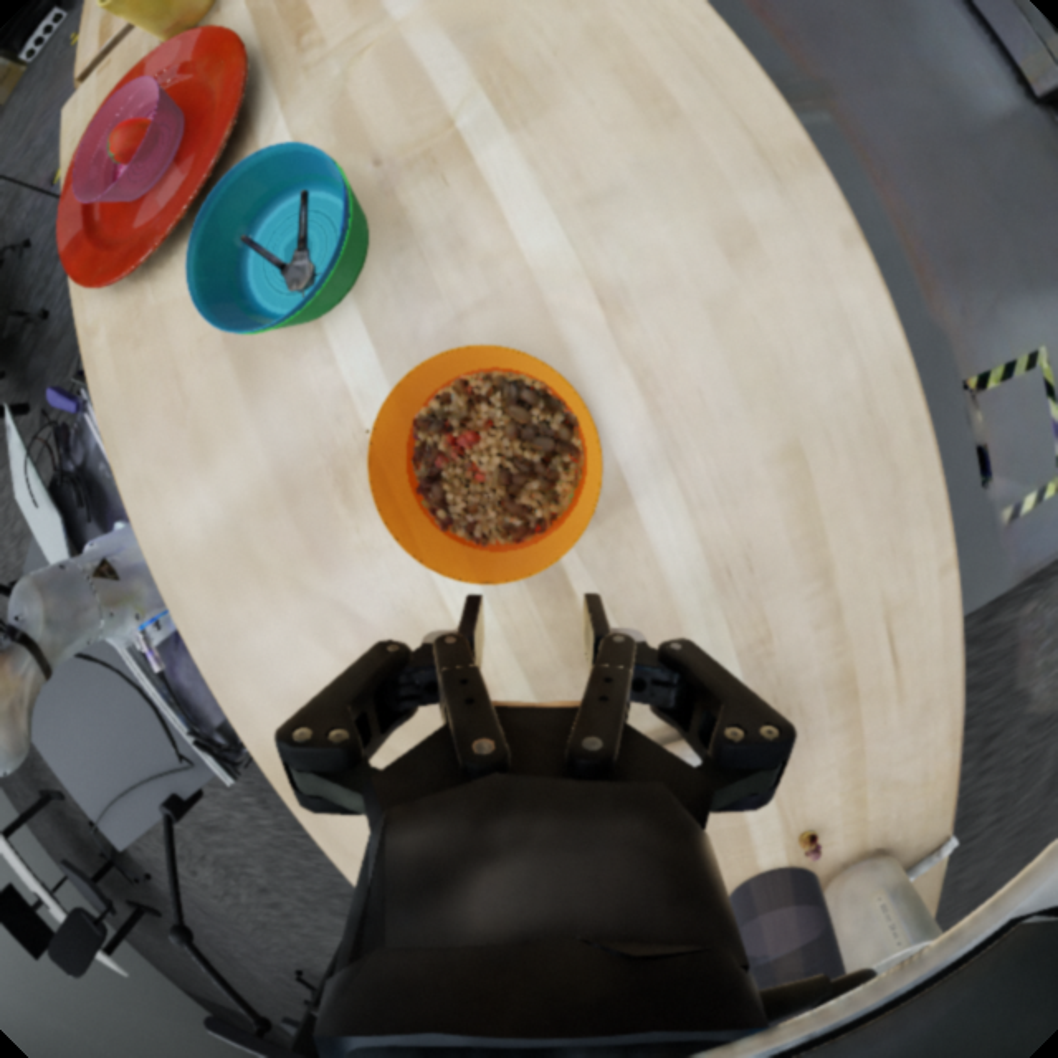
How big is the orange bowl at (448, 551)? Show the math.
True size: about 12.3 cm
Opposite edges: (400, 380), (570, 550)
Size in pixels = sqrt((570 - 400)^2 + (550 - 380)^2) = 240 px
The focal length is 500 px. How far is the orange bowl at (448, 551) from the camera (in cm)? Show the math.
Depth = focal length * true size / size in pixels = 500 * 12.3 / 240 = 25.6 cm
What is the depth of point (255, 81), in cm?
24.2
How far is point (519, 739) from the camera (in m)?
0.120
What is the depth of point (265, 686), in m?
0.355
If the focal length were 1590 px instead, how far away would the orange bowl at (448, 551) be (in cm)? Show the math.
Depth = focal length * true size / size in pixels = 1590 * 12.3 / 240 = 81.5 cm
